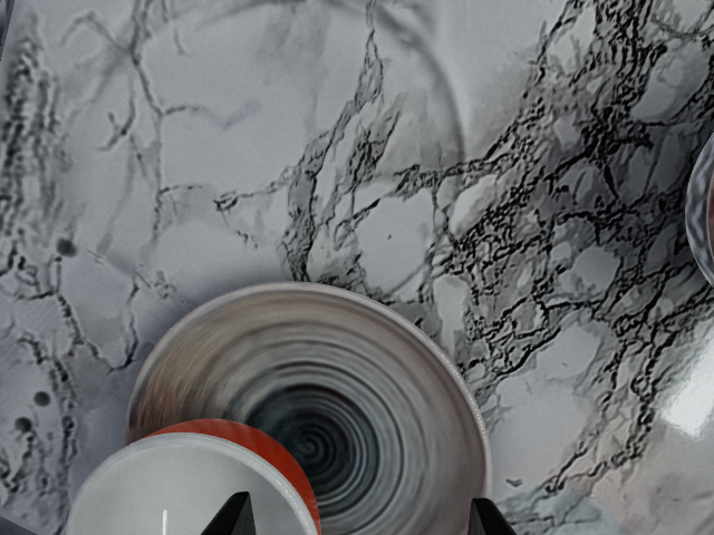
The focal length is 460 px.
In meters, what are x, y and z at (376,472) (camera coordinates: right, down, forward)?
(0.011, 0.111, 0.250)

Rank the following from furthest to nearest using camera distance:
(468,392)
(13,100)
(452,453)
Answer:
(13,100)
(452,453)
(468,392)

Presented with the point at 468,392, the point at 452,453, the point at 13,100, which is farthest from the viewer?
the point at 13,100

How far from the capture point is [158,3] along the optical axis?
23.9 centimetres

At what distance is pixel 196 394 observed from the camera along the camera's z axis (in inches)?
10.13

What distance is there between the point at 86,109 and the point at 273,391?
186 mm

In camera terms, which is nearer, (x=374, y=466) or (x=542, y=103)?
(x=542, y=103)

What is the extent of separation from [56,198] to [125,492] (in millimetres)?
166

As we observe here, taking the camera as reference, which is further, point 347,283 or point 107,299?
point 107,299

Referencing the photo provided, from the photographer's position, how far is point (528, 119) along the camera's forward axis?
22.2cm

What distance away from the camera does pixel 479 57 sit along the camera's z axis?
0.725 feet

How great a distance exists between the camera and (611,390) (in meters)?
0.23

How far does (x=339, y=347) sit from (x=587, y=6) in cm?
20.2

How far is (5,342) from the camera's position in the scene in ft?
0.92

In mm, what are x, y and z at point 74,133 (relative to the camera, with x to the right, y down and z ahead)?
(-158, -75, 256)

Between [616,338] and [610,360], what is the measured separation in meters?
0.01

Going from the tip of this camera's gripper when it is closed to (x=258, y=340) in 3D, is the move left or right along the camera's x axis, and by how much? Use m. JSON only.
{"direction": "left", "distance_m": 0.054}

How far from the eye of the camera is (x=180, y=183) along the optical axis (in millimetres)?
251

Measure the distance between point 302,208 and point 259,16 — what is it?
9.9cm

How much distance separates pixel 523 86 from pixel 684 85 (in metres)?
0.07

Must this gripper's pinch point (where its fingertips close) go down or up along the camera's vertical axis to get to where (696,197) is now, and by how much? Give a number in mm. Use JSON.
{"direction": "up", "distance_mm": 77}

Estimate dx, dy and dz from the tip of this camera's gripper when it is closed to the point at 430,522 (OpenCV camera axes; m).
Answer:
(0.039, 0.087, 0.154)

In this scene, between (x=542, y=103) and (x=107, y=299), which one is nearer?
(x=542, y=103)

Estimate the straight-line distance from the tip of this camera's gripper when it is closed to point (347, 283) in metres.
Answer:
0.16

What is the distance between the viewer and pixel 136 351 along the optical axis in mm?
269

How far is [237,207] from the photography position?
249 mm

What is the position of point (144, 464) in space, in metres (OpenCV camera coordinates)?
(-0.109, 0.101, 0.236)
